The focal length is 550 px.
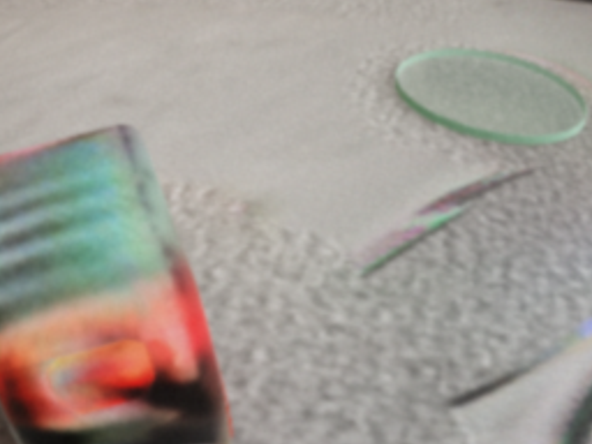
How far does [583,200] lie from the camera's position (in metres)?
0.194

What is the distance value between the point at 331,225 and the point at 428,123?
3.38 inches

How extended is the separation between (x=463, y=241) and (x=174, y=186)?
10.6 cm

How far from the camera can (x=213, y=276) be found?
0.538ft

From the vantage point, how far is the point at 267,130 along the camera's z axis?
0.763 feet

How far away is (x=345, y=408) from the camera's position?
12.9 cm

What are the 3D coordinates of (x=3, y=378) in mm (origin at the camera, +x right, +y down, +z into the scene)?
(-41, 22, 67)

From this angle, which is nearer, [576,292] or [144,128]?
[576,292]

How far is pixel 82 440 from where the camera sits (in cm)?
7.4

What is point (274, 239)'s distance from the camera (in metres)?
0.177

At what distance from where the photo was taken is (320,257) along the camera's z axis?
0.171 metres

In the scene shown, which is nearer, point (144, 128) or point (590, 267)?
point (590, 267)

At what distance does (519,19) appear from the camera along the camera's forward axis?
1.205 ft

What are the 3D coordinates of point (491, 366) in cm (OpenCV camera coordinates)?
(5.2, 3.9, 13.7)

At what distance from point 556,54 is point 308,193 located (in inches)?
8.83

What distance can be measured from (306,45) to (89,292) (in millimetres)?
268

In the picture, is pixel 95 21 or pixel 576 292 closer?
pixel 576 292
